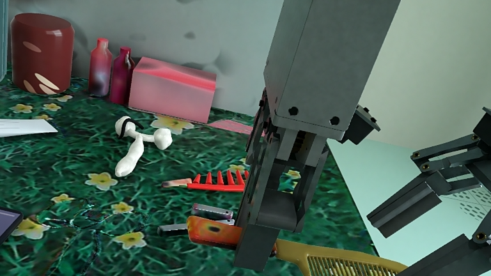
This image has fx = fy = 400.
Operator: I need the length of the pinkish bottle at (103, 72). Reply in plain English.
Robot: 10.3 centimeters end to end.
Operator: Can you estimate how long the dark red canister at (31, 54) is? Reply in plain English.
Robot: About 13.9 centimeters, I think.
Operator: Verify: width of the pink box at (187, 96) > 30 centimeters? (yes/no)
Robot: No
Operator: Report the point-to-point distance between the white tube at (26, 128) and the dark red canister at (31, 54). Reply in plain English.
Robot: Somewhere around 15.5 centimeters.
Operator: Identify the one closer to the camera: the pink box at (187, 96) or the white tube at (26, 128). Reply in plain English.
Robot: The white tube is in front.
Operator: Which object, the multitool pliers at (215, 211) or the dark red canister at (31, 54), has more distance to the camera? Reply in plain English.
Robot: That's the dark red canister.
